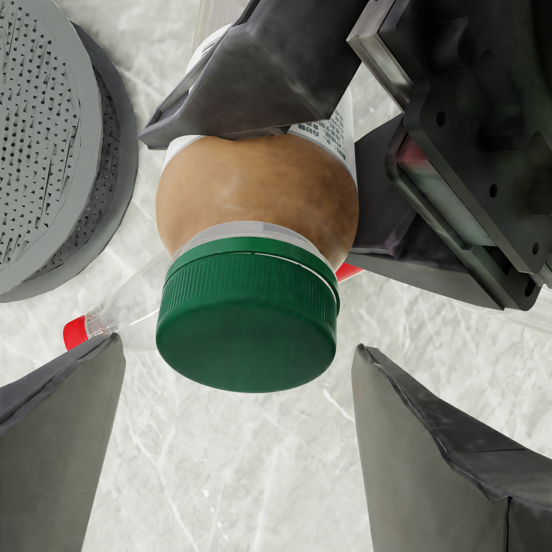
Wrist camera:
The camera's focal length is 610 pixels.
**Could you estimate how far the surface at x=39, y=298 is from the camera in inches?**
15.8 inches

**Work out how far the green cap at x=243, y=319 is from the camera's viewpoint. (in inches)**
4.8 inches

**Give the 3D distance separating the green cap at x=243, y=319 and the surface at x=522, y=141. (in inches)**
2.4 inches

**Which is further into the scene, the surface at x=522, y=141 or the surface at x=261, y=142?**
The surface at x=261, y=142

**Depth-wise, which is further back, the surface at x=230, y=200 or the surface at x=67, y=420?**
The surface at x=230, y=200

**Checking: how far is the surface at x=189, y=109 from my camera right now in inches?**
5.2 inches

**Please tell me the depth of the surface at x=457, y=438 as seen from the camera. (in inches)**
3.5 inches

